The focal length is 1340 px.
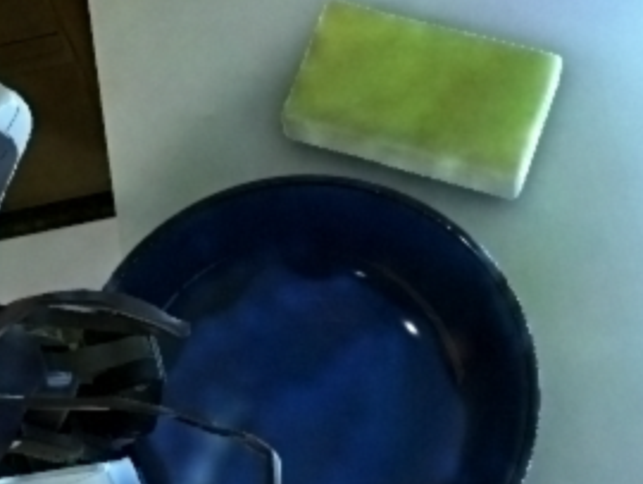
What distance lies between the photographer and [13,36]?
113.8 cm

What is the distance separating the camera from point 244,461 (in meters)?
0.576

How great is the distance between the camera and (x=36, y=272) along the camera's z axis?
817 mm

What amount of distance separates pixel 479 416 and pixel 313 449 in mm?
73

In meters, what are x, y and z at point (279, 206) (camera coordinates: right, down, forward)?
(-0.018, -0.015, 0.575)

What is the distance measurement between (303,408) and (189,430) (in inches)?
2.01

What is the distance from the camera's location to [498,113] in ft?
2.038

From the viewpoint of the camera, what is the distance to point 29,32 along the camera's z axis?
3.728 feet

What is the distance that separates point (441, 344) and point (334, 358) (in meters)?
0.048

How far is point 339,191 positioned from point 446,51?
108mm

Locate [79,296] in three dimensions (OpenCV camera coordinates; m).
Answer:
(-0.061, 0.014, 0.334)

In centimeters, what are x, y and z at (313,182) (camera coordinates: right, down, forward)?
(-0.4, -2.4, 56.3)

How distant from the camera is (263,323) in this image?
1.955 feet

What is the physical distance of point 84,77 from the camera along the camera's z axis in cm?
124.9

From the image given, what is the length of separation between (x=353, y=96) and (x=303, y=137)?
0.100ft

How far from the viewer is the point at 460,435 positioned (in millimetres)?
563

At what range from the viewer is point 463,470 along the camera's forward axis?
1.816ft
